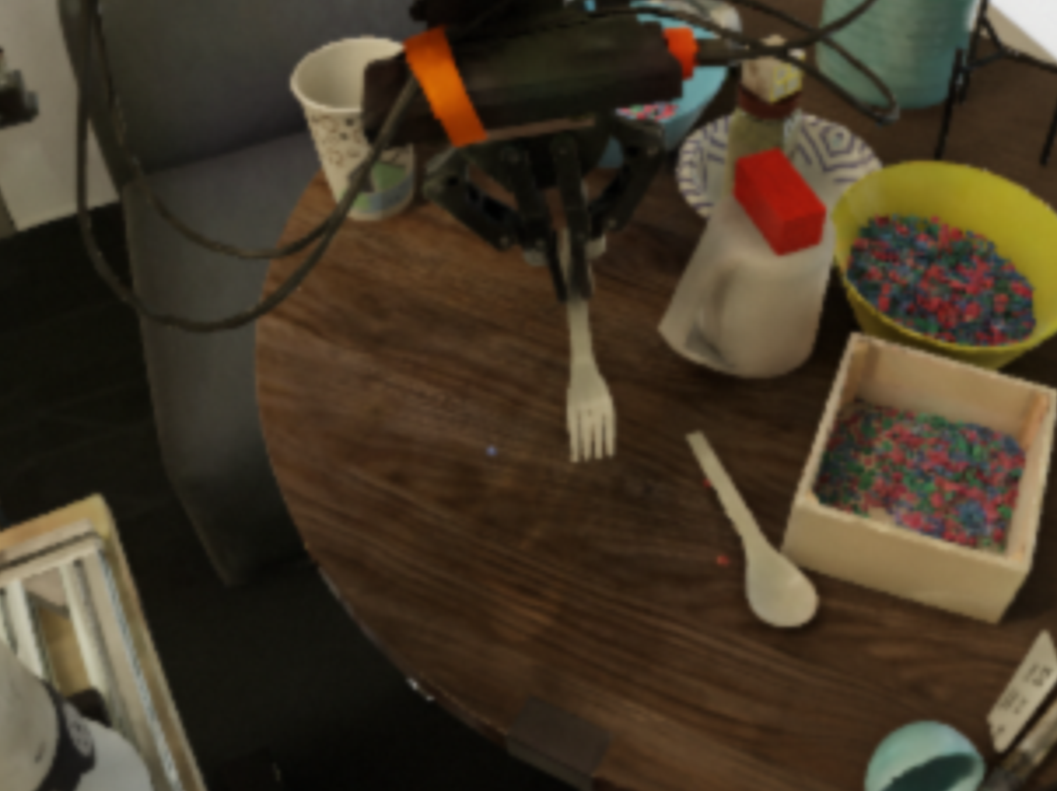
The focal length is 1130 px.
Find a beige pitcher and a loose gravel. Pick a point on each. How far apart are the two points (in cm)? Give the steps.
Beige pitcher: at (747, 320), depth ~ 68.6 cm
Loose gravel: at (988, 446), depth ~ 66.6 cm
Offset in the image plane ~ 16.9 cm
Depth offset = 68.6 - 66.6 = 2.0 cm
Total distance = sqrt(offset in the image plane**2 + depth offset**2) = sqrt(16.9**2 + 2.0**2) = 17.0 cm
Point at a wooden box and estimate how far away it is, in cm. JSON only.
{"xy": [950, 572], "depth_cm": 57.4}
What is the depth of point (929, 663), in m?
0.577
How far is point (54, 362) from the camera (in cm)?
201.4
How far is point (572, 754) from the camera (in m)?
0.537
